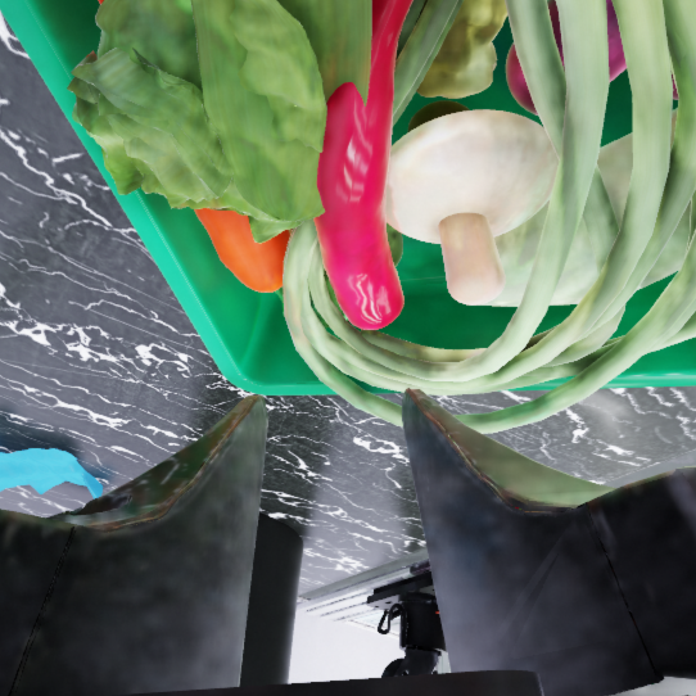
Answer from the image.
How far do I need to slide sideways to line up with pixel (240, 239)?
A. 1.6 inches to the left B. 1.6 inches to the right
A.
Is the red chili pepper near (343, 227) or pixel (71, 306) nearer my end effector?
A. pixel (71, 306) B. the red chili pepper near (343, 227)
B.
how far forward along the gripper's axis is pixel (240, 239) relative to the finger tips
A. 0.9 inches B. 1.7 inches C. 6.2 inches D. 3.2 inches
D.
